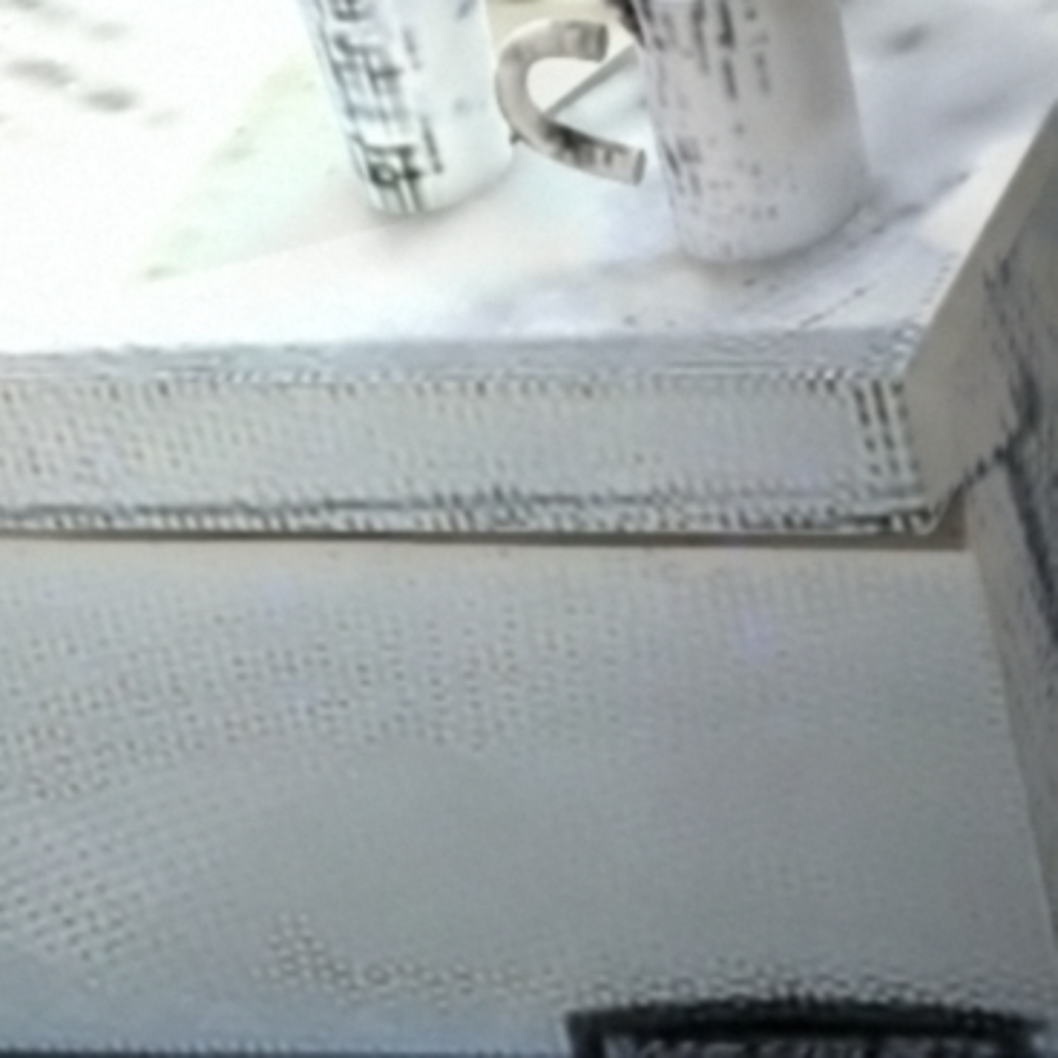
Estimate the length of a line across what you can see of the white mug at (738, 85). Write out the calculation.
Real size: about 5.8 cm
Edge pixels: (646, 104), (850, 64)
Size in the image = sqrt((850 - 646)^2 + (104 - 64)^2) = 208 px
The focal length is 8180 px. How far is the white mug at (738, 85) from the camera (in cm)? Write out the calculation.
Distance = focal length * real size / size in the image = 8180 * 5.8 / 208 = 228.1 cm
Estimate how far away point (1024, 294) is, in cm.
226.1
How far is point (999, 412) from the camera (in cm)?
224.3
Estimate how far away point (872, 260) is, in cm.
223.3
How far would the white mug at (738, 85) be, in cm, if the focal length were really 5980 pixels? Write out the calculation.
Distance = focal length * real size / size in the image = 5980 * 5.8 / 208 = 166.8 cm
